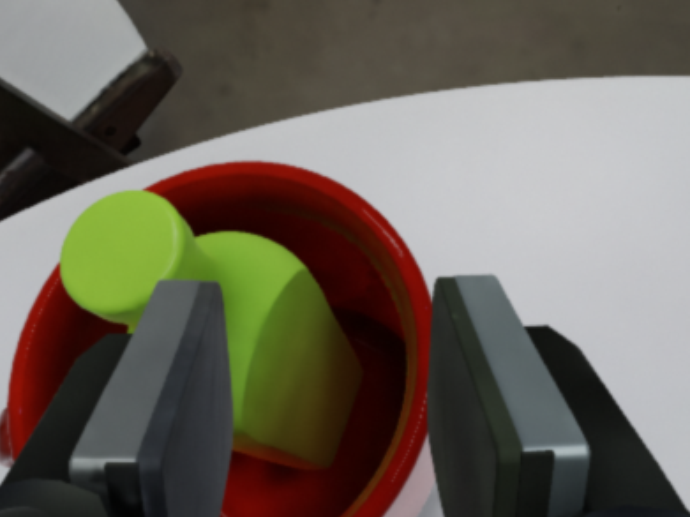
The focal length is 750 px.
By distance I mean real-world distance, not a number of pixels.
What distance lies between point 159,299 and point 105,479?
0.03 meters

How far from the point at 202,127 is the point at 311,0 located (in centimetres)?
28.3

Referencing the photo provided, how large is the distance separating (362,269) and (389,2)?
1.13 meters

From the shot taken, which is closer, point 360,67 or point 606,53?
point 606,53

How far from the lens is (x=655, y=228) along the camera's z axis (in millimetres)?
229

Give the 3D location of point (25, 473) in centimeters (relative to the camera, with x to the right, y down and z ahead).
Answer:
(-2.4, 1.6, 5.6)

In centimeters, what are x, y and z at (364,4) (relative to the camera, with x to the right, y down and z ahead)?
(3.1, -41.2, 123.6)

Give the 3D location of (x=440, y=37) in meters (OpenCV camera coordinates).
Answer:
(0.147, -0.340, 1.177)

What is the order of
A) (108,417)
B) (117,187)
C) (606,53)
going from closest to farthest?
(108,417) → (117,187) → (606,53)

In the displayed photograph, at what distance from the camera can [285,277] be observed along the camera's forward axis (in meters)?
0.15

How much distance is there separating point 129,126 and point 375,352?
1.825ft

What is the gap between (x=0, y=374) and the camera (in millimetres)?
258

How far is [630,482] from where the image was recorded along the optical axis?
0.179 ft

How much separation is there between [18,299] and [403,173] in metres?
0.14

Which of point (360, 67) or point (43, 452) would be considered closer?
point (43, 452)

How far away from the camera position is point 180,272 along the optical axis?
0.12 meters

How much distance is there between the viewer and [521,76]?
1.12 metres

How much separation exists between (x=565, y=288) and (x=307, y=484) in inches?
3.80

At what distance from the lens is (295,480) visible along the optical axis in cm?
22.0

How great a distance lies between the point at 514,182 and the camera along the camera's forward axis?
24.5cm

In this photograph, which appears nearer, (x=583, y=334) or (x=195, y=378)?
(x=195, y=378)

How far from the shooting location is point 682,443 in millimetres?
204

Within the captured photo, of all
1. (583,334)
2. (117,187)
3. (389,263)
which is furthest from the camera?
(117,187)
